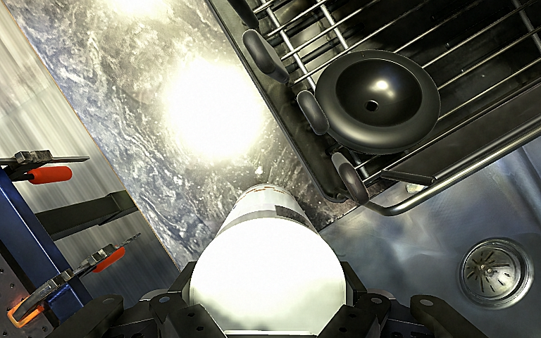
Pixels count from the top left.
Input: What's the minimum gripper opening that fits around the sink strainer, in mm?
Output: About 91 mm
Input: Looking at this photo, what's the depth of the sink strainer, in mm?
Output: About 505 mm
